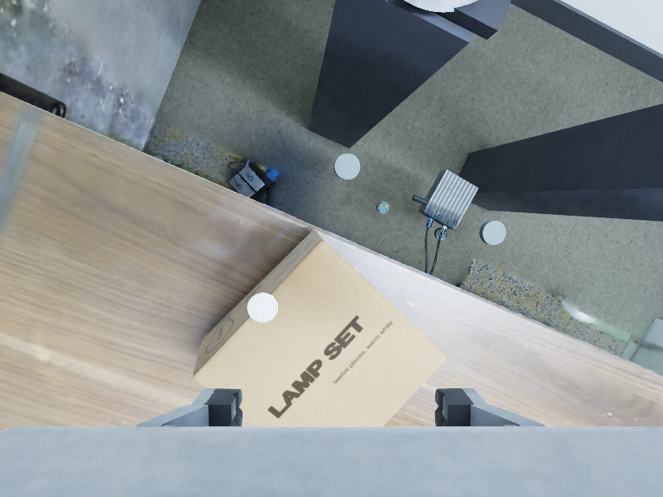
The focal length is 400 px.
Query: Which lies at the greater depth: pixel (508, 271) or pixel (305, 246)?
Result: pixel (508, 271)
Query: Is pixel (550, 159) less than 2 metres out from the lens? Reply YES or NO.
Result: YES
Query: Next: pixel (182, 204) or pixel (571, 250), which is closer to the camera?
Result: pixel (182, 204)
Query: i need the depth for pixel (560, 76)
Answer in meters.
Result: 1.29
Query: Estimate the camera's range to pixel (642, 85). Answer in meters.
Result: 1.32
